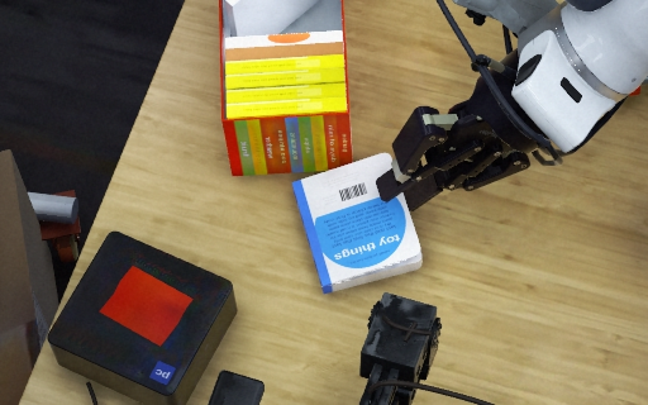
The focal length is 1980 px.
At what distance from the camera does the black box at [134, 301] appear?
1.60 m
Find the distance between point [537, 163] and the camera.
1.70 m
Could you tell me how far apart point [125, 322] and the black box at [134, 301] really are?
0.02 m
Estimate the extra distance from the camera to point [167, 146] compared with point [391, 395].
0.25 m
